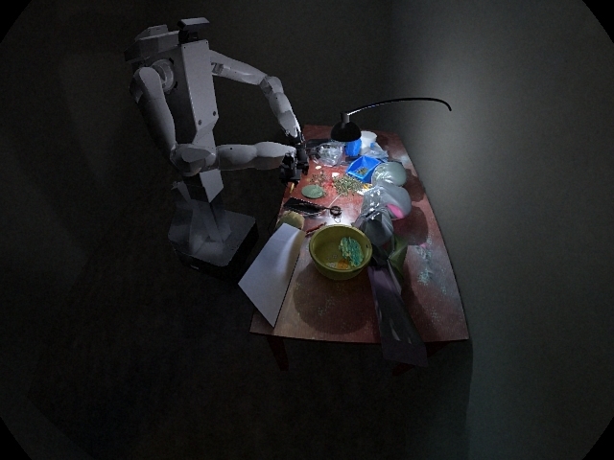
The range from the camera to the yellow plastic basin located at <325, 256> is 95.0 centimeters.
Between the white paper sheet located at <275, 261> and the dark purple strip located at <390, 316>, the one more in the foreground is the dark purple strip.
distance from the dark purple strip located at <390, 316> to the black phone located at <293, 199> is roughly 71.0 centimeters
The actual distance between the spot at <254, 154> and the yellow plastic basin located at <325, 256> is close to 48.9 centimeters.
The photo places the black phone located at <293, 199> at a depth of 118.1 centimeters.
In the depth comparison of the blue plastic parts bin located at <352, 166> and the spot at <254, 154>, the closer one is the spot at <254, 154>.
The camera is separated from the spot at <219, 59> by 102.5 centimeters.
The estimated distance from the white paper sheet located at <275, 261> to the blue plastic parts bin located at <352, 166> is 75.5 centimeters.
